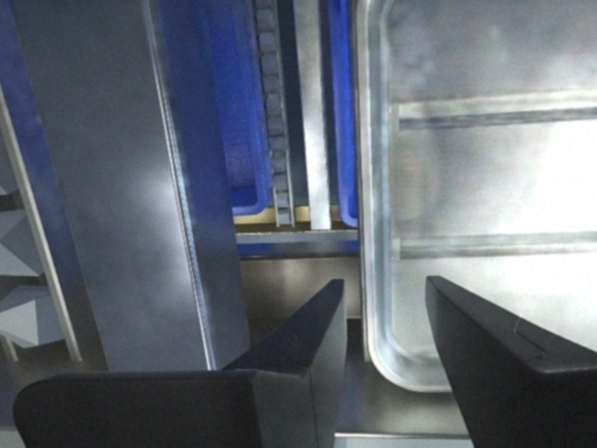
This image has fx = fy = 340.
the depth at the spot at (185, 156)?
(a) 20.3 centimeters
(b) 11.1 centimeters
(b)
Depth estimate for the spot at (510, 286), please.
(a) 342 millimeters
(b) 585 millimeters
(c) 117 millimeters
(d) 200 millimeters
(c)
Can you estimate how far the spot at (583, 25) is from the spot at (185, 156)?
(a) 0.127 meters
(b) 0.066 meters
(a)
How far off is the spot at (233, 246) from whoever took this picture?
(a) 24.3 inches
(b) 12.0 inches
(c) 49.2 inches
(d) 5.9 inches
(d)
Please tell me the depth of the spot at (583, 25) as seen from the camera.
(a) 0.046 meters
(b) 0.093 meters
(b)
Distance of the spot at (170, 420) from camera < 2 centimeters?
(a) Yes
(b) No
(b)
